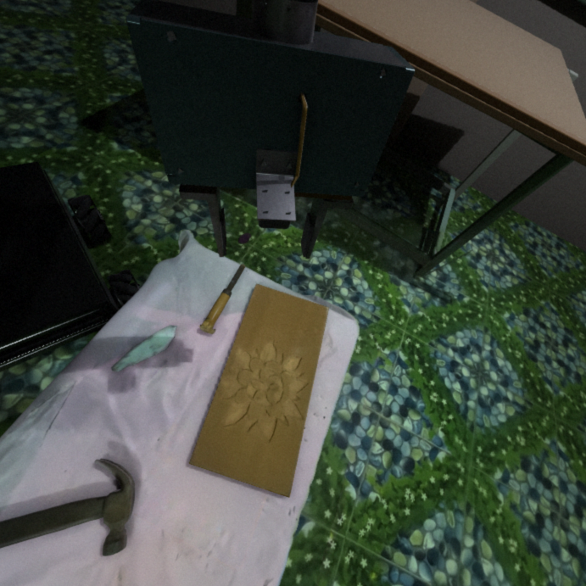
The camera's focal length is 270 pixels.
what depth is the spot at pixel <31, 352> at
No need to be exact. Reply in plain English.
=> About 28 in.
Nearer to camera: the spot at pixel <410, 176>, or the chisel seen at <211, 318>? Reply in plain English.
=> The chisel seen at <211, 318>, I think.
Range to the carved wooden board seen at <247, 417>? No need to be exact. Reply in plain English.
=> Around 18 in.
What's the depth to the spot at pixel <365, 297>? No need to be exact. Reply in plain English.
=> Its depth is about 49 in.
